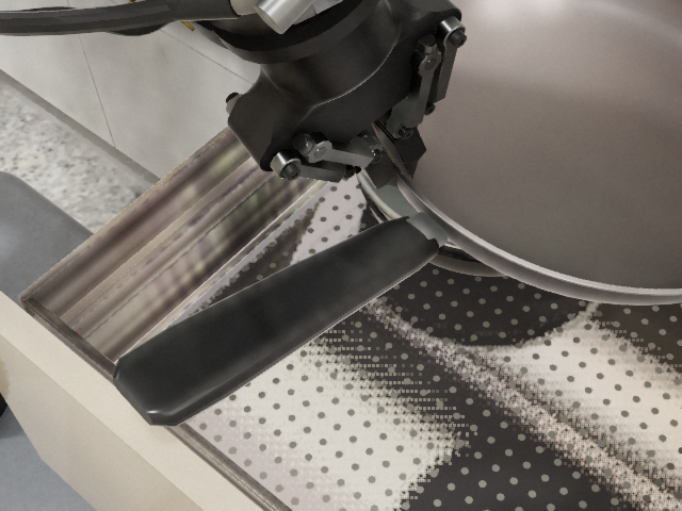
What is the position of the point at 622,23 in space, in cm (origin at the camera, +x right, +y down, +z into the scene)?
(15.8, -13.0, 58.7)

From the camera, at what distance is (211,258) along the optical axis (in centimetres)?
79.5

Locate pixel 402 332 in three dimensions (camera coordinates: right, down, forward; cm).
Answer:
(4.6, 5.8, 78.3)

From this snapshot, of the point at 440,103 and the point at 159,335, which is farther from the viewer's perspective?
the point at 440,103

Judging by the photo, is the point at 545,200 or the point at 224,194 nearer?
the point at 545,200

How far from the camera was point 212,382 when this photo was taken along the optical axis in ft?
1.186

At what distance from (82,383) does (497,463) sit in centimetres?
29.7

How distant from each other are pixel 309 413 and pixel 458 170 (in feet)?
0.948

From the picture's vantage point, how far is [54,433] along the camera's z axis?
0.690 m

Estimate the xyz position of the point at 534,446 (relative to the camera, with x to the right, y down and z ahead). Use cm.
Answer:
(13.3, 13.2, 72.1)

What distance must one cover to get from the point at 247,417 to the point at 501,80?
0.320 metres

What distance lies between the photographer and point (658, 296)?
43.6cm

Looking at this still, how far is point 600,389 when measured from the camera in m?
0.745

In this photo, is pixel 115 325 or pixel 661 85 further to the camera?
pixel 115 325

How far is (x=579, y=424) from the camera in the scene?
2.393 feet

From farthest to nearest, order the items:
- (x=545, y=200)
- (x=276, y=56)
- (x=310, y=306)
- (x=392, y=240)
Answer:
(x=545, y=200) > (x=392, y=240) > (x=310, y=306) > (x=276, y=56)

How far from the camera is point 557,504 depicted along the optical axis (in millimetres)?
695

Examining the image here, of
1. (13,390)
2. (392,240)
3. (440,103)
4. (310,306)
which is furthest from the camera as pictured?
(13,390)

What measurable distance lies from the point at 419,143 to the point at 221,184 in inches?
13.54

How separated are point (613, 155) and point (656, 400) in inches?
10.65

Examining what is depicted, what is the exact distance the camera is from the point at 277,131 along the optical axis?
1.220 feet

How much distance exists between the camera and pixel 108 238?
0.684m

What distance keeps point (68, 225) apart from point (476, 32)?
0.683 m
